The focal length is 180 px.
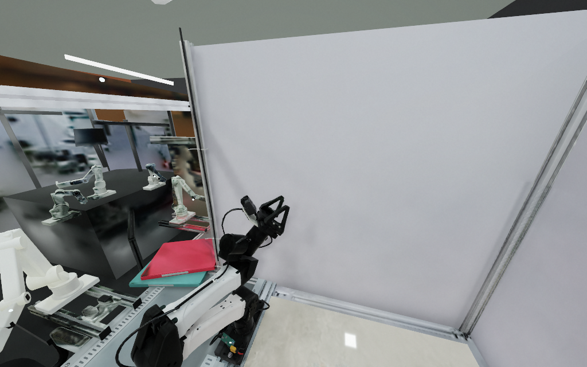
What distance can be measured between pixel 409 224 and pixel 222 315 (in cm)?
62.9

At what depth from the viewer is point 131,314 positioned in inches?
27.51

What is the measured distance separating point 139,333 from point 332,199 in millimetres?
590

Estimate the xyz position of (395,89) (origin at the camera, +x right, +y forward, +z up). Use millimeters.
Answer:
(272, 486, 251)

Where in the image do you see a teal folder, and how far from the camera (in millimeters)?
(136, 281), 813 millimeters

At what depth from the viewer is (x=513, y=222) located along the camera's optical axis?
0.518m

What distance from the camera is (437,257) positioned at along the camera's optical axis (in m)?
0.609

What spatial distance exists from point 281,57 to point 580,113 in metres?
0.707

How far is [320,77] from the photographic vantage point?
52.3cm

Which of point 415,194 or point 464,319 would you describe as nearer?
point 415,194

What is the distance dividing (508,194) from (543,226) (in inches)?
3.89

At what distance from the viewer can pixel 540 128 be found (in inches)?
17.27

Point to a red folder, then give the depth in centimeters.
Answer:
(178,258), 91.8 centimeters

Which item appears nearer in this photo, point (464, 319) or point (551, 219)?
point (551, 219)

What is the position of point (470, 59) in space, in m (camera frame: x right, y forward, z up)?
(0.417, 0.430, 0.292)

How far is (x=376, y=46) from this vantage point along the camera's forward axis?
468 mm

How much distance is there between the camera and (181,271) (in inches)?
33.20

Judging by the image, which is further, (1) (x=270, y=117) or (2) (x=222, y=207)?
(2) (x=222, y=207)

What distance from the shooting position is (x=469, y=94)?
17.77 inches
